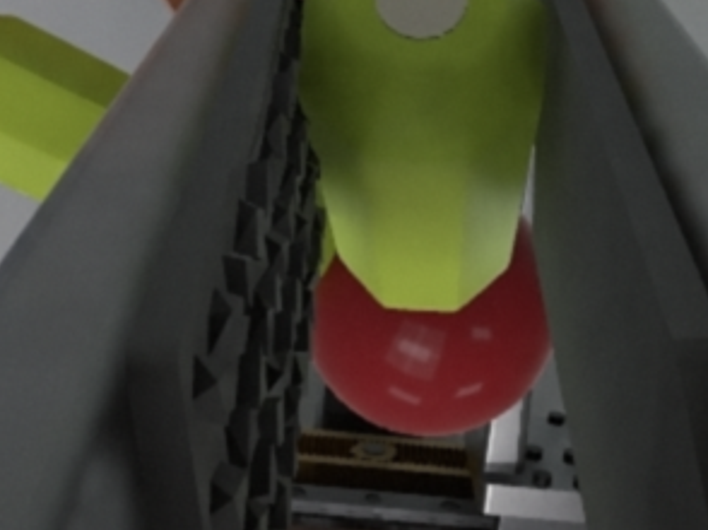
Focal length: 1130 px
### what depth is the yellow green stick seen at column 432, row 109 at
Use millimetres.
The depth of the yellow green stick seen at column 432, row 109 is 72 mm.

### how far between the spot at pixel column 128, row 328 and the yellow green stick seen at column 432, row 109
Use millimetres.
Measured point to point, the spot at pixel column 128, row 328 and the yellow green stick seen at column 432, row 109 are 34 mm apart.

### does the spot at pixel column 347, row 121 sit further than 100 mm away from the lens
No

### What's the straight distance from the spot at pixel column 268, row 372 over to the spot at pixel column 59, row 143? Use millimetres.
The spot at pixel column 268, row 372 and the spot at pixel column 59, row 143 sit about 68 mm from each other.

### The spot at pixel column 157, row 49 and the spot at pixel column 439, row 389: which of them is farther from the lens?
Comparing the spot at pixel column 439, row 389 and the spot at pixel column 157, row 49, the more distant object is the spot at pixel column 439, row 389.

### Next, the distance between the spot at pixel column 506, row 167 and the spot at pixel column 439, row 389. Use millimetres.
The 3D distance between the spot at pixel column 506, row 167 and the spot at pixel column 439, row 389 comes to 56 mm.

